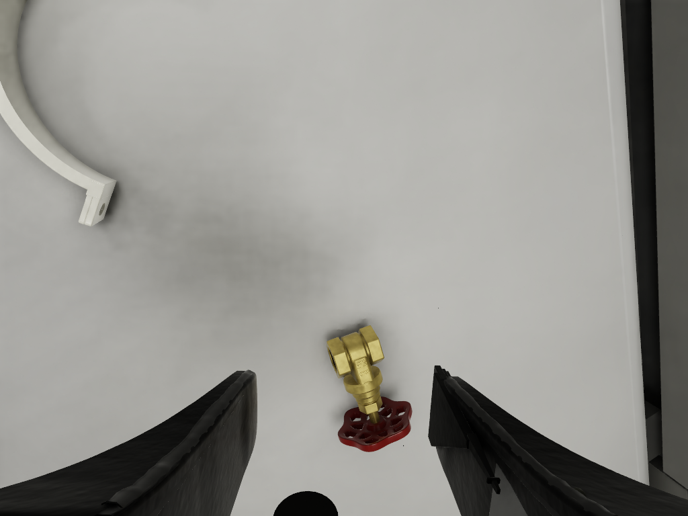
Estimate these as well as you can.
[INFO] distance from camera to the brass gate valve at (379,428) (cm): 24.2
[INFO] distance from camera to pixel (164,105) (cm): 18.4
[INFO] distance from camera to pixel (250,3) (cm): 18.3
[INFO] distance from camera to the white pipe clamp at (20,105) (cm): 15.8
